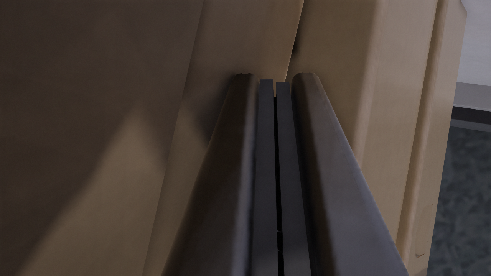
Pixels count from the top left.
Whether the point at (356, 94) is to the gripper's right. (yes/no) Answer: yes
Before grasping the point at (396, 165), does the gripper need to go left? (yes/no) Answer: no
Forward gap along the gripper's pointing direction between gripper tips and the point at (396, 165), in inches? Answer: approx. 1.6 inches
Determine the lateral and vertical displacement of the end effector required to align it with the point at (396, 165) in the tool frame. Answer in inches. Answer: 1.2 inches to the right / 0.9 inches down
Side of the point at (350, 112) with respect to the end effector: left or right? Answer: right
